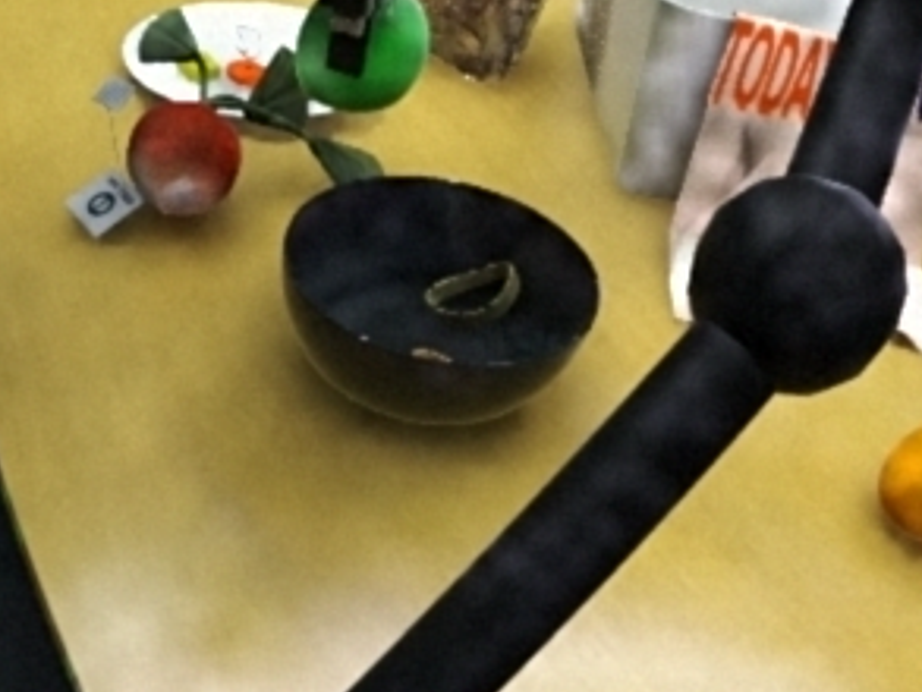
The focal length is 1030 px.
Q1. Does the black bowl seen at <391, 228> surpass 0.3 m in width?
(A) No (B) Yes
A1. A

